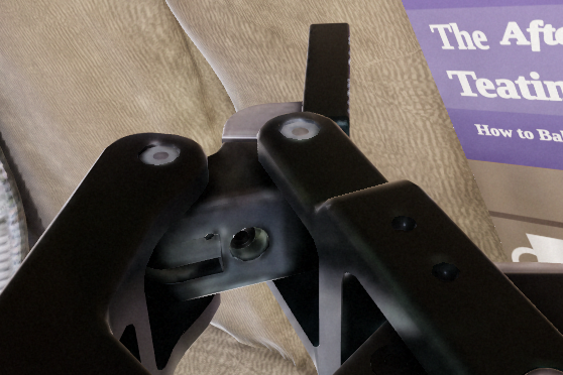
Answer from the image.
closest to end effector among the surface at (125, 91) and the surface at (547, 108):
The surface at (547, 108)
